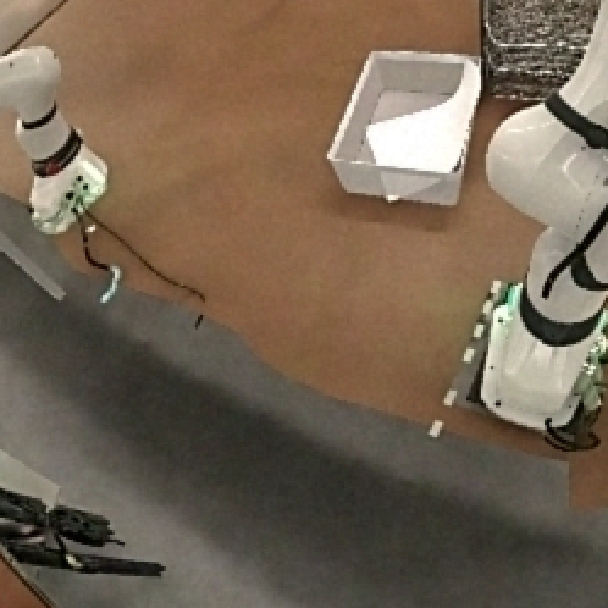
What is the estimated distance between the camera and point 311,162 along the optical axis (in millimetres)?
1058

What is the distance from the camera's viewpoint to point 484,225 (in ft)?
2.928

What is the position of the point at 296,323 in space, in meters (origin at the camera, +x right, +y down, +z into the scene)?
(-0.012, 0.033, 0.896)

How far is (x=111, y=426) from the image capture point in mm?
1717

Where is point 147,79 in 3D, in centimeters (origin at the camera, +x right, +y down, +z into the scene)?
(-44.6, -62.3, 135.8)

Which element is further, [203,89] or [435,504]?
[435,504]

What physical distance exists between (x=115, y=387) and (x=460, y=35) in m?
1.551

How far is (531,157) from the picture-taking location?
466 mm

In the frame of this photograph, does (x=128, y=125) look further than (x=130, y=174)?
Yes

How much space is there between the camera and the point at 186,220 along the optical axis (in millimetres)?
1062

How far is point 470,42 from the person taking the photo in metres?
1.122

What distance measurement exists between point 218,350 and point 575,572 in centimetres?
129.1

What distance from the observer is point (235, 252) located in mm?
995

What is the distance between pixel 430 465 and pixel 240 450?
0.560 m

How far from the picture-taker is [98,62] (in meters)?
1.485

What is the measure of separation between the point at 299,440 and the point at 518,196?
3.956 feet
